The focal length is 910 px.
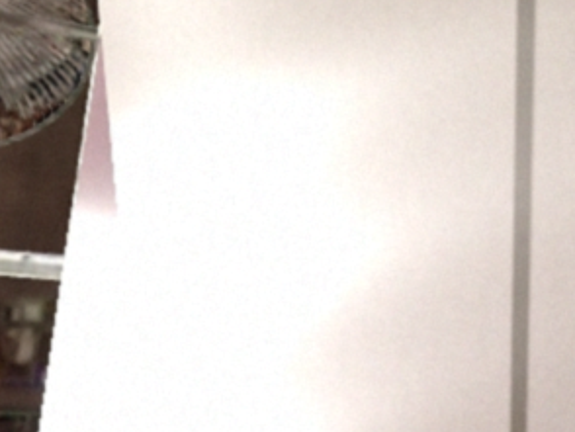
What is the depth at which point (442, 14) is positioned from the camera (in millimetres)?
167

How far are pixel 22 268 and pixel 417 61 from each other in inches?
69.78

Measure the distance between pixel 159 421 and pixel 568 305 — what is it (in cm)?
32.0

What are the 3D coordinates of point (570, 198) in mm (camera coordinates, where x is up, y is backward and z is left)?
(3, -139, -44)

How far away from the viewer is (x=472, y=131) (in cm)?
16.2

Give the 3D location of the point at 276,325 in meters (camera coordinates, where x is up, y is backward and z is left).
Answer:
(-0.032, -0.267, 0.003)

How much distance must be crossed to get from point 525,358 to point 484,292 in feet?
0.051

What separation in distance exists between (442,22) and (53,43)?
1.873m

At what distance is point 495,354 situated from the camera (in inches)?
6.39

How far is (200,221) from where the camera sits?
0.327 m

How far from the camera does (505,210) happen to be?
155 mm

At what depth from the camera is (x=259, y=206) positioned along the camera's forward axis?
0.882ft

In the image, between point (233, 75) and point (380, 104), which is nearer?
point (380, 104)

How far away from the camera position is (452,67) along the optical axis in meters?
0.166

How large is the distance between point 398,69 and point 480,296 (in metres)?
0.050

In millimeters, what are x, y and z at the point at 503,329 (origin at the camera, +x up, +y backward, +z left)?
(-20, -159, -39)

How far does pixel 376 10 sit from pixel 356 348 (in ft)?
0.260

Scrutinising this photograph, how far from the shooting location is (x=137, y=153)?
404 millimetres

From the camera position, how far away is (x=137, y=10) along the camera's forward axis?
14.71 inches
